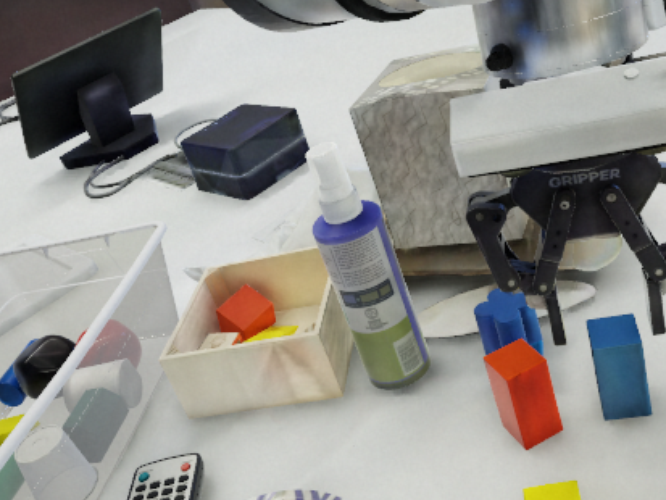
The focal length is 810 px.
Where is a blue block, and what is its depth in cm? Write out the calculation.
Location: (618, 392)
Endpoints: (611, 316), (629, 417)
Span in the image = sqrt((629 - 611)**2 + (417 - 316)**2) = 103 px
Real span ~ 6.6 cm
Distance from the camera = focal length * real span / span in the image = 810 * 6.6 / 103 = 51.9 cm
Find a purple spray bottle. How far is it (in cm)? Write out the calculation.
Location: (376, 300)
Endpoints: (338, 299), (403, 277)
Span in the image = sqrt((403 - 338)**2 + (299 - 277)**2) = 69 px
Real span ~ 4.9 cm
Distance from the camera = focal length * real span / span in the image = 810 * 4.9 / 69 = 57.5 cm
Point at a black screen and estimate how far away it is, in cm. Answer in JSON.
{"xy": [71, 84], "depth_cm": 123.8}
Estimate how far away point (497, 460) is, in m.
0.515
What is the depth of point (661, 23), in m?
0.425
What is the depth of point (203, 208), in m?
1.008
